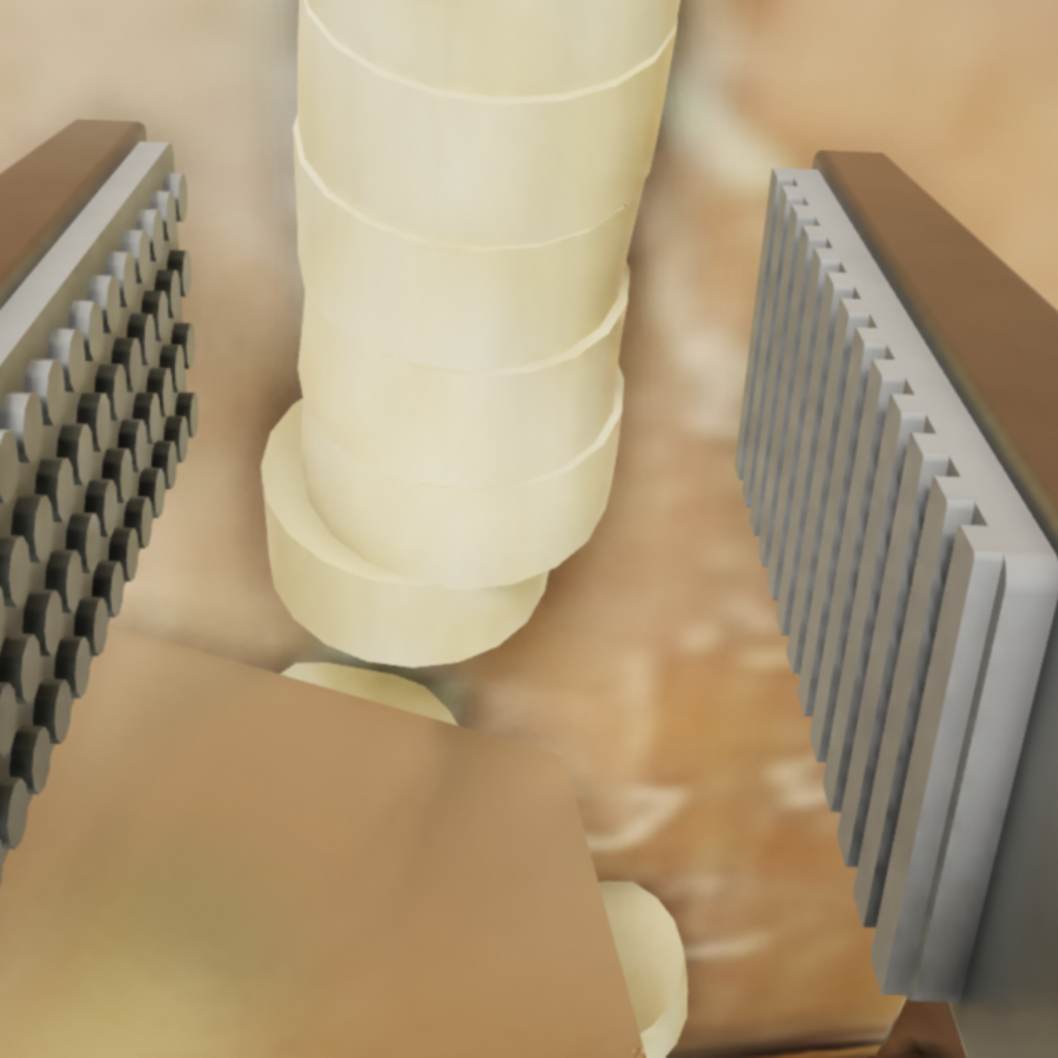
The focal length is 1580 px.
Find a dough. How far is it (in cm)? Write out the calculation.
Position in the image: (398, 153)
Endpoints: (297, 116), (656, 141)
Size in the image = sqrt((656 - 297)**2 + (141 - 116)**2) = 360 px
True size ~ 2.3 cm
Depth = focal length * true size / size in the image = 1580 * 2.3 / 360 = 10.1 cm
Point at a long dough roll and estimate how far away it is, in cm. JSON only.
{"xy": [495, 536], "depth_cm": 12.1}
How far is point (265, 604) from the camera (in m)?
0.162
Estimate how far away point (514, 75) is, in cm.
9.2
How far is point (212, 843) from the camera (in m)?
0.145
